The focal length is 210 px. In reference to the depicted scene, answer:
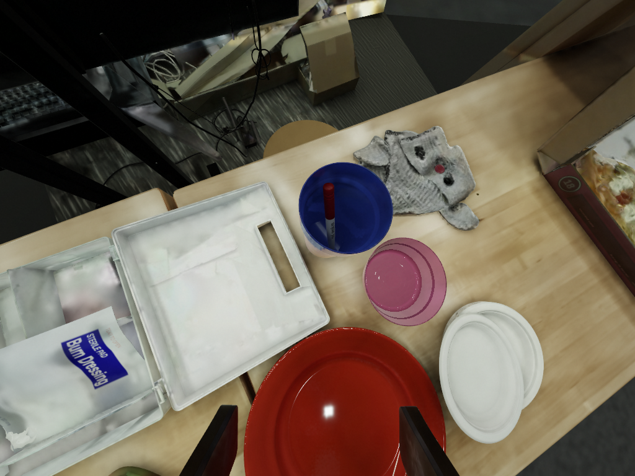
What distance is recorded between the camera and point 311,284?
0.305 m

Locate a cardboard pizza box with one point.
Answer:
(599, 225)

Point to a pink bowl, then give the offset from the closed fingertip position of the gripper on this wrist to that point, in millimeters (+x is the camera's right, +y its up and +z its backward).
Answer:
[394,277], offset (120, 18, -236)

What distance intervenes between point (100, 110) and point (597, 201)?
1.076 meters

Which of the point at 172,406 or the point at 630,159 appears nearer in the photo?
the point at 172,406

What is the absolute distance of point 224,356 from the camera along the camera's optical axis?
0.281 meters

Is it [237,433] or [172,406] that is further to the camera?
[172,406]

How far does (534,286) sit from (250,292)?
0.474 meters

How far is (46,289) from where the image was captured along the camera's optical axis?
0.262 m

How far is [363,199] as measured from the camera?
23.8cm

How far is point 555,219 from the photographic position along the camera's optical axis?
0.390 m

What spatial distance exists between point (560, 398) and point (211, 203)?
61.6 centimetres

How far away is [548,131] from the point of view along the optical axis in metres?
0.429

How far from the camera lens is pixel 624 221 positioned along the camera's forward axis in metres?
0.377

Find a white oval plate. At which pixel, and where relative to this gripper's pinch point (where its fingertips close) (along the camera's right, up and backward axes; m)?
(489, 367), offset (0.251, -0.109, -0.212)

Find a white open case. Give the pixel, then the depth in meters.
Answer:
(182, 321), 0.280 meters

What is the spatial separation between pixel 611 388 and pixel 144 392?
0.688 metres

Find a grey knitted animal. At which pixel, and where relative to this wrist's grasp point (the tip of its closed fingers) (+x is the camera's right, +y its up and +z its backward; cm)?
[423,166], offset (18.8, 20.7, -27.7)

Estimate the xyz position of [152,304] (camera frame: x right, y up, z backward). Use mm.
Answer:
(-217, -88, -276)

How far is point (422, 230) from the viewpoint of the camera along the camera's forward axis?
1.173ft

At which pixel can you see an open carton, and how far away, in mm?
(325, 81), 1330 mm

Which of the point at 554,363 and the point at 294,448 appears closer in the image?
the point at 294,448

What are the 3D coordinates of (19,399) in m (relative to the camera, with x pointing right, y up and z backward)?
(-0.312, -0.169, -0.219)
